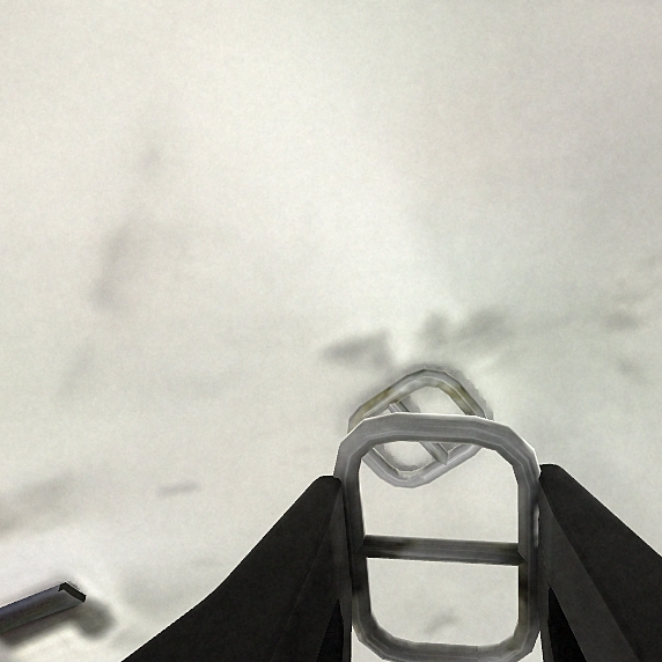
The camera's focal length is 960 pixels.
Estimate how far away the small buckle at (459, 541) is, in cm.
11.1
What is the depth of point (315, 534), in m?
0.09
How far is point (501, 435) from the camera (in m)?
0.11
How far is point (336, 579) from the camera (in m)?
0.10
